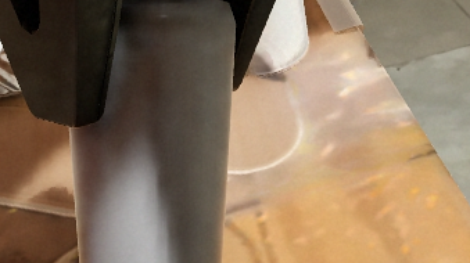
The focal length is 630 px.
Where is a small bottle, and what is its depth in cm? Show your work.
Position in the image: (144, 141)
Endpoints: (72, 170), (227, 179)
Size in pixels = sqrt((227 - 72)**2 + (179 - 170)**2) = 155 px
Actual size ~ 2.6 cm
Distance from the camera = focal length * actual size / size in pixels = 630 * 2.6 / 155 = 10.6 cm
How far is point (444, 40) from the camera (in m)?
1.596
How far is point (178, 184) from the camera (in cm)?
10.1
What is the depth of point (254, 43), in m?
0.116
